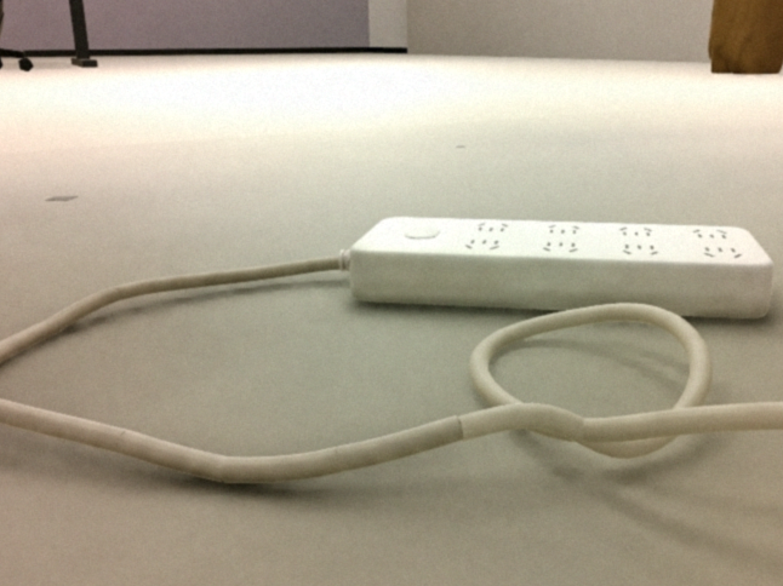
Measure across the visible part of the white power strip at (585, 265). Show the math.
Actual span ≈ 22.3 cm
Endpoints: (339, 255), (773, 274)
Span in the image = sqrt((773 - 339)^2 + (274 - 255)^2) = 434 px
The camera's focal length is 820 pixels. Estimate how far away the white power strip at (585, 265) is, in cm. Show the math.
Depth = focal length * actual span / span in the image = 820 * 22.3 / 434 = 42.1 cm
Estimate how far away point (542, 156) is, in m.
0.995
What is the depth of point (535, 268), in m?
0.423
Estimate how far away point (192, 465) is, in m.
0.264
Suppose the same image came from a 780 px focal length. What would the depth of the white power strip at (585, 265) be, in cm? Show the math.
Depth = focal length * actual span / span in the image = 780 * 22.3 / 434 = 40.1 cm
